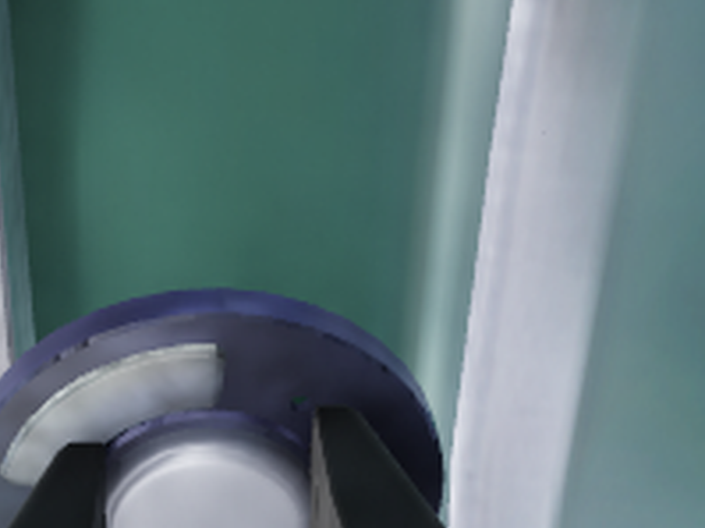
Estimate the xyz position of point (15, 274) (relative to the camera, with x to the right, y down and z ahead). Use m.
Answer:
(-0.035, 0.001, 0.181)

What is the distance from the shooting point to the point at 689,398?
19.0cm

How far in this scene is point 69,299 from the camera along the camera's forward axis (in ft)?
0.623

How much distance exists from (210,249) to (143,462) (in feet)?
0.196

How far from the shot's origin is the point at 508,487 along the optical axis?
20.0 cm

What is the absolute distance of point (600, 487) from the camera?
0.199 metres

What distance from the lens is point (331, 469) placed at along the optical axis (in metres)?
0.115

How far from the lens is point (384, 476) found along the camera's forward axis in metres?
0.114

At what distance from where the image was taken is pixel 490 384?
0.627ft

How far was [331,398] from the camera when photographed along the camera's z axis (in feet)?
0.422

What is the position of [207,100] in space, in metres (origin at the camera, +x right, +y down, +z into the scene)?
(-0.014, -0.016, 0.174)

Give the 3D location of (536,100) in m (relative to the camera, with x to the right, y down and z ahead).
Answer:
(0.018, -0.016, 0.170)

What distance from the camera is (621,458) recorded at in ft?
0.643
